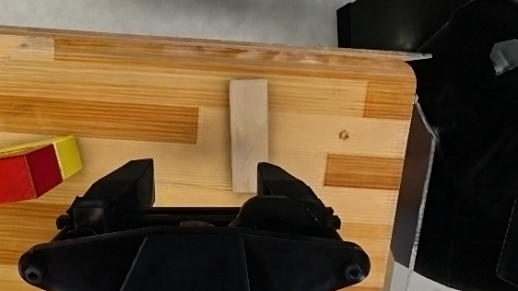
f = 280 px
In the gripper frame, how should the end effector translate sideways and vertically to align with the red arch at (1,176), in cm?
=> 13.1 cm to the left / 1.1 cm down
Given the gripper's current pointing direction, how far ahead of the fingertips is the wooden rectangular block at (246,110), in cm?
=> 7.6 cm
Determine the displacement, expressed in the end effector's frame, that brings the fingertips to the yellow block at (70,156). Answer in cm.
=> 11.1 cm to the left / 1.2 cm down / 7.6 cm forward
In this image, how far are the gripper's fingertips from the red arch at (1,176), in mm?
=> 134 mm
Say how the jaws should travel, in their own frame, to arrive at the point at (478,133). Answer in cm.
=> 28.5 cm to the right / 1.4 cm down / 16.1 cm forward
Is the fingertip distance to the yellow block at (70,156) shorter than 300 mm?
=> yes
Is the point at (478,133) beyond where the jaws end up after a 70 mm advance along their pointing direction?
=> yes
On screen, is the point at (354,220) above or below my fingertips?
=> below
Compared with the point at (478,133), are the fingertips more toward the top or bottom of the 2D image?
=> bottom
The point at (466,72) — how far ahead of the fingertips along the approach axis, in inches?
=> 7.5 in
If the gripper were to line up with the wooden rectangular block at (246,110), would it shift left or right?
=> right
